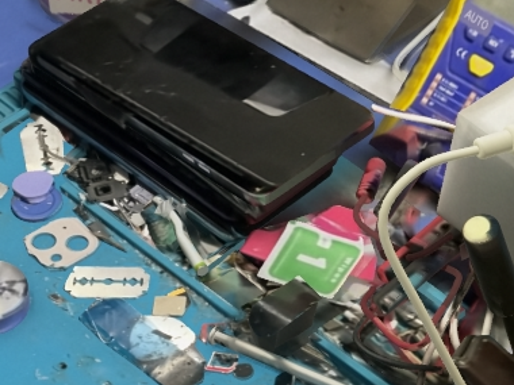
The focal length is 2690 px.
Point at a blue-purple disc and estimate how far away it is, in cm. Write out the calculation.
Position in the image: (53, 203)
Opposite edges: (12, 211), (63, 202)
Size in pixels = √((63 - 12)² + (211 - 202)²) = 52 px
Real size ≈ 2.9 cm
Distance from the camera = focal length × real size / size in pixels = 2690 × 2.9 / 52 = 150.0 cm
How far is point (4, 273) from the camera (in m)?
1.476
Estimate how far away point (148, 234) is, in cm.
151.5
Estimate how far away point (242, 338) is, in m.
1.461
